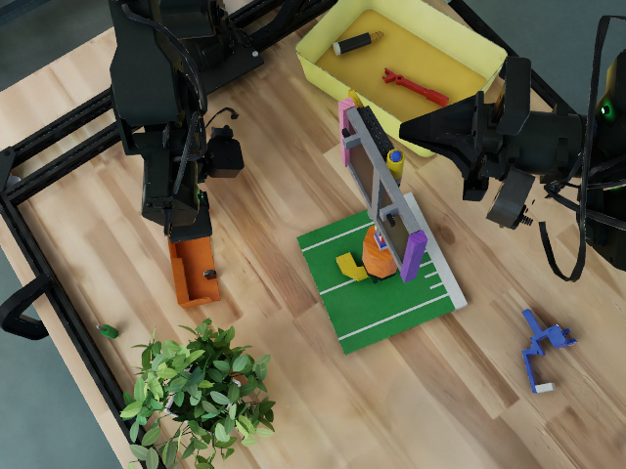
Next, the distance between the black cylinder seen at [358, 39] and the orange tray seen at [198, 269]. approximately 16.5 inches
Less than 20 inches between the lens and the black cylinder seen at [358, 39]? no
is the surface at [505, 143] more distant from the lens than the green plant seen at [196, 390] no
From the camera, how far is the yellow bent block seen at [352, 272]? approximately 30.0 inches
So how far away from us is the orange tray seen at [198, 269] in this picture? approximately 31.8 inches
Looking at this photo, what's the depth of the surface at [422, 355]? approximately 29.7 inches
